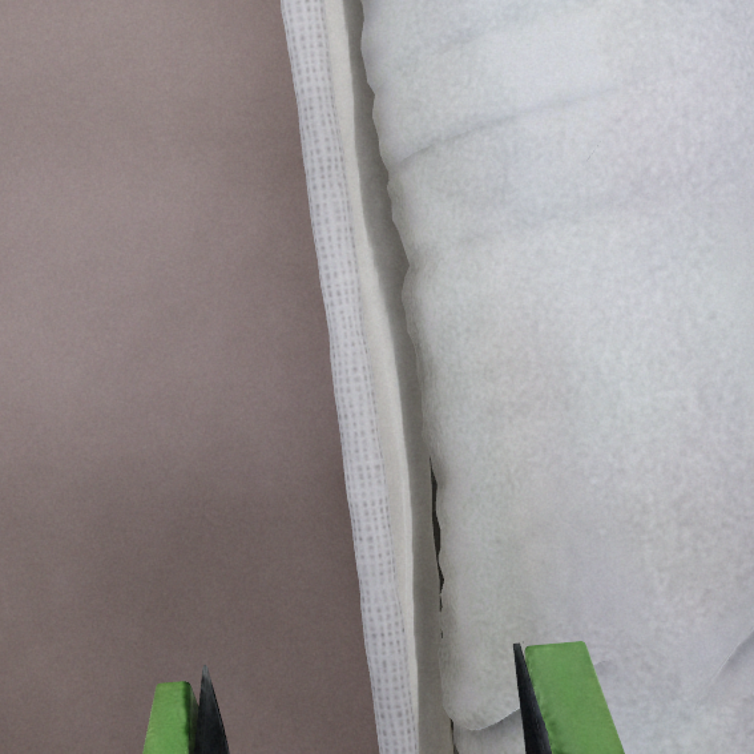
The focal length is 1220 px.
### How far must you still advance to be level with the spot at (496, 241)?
4.0 inches

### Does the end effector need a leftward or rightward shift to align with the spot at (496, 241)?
Right

